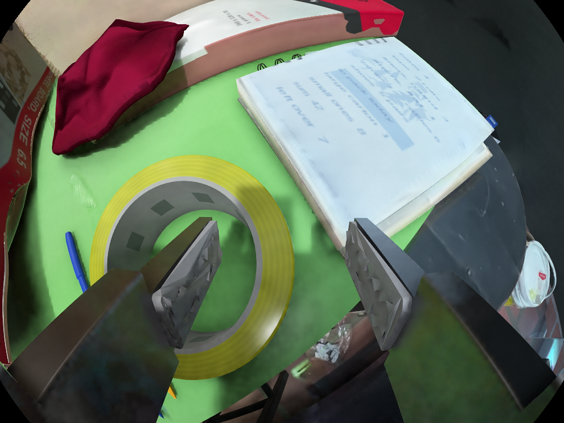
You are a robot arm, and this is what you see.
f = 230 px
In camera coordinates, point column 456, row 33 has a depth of 695 mm.
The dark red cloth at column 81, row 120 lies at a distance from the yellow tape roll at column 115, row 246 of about 122 mm.
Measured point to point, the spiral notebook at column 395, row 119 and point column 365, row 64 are 67 mm apart.
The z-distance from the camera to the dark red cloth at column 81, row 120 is 123 mm.
